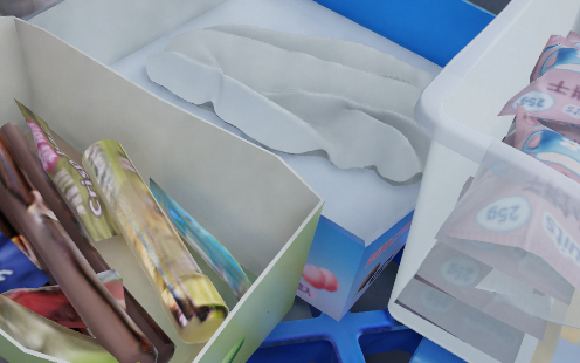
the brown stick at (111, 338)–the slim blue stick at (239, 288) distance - 9.4 cm
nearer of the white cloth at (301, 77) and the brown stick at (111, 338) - The brown stick
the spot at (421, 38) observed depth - 61.7 cm
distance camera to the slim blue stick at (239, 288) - 38.4 cm
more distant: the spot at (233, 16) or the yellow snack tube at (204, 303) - The spot at (233, 16)
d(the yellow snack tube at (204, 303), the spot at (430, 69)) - 33.5 cm
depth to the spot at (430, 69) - 61.4 cm
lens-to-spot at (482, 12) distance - 57.7 cm
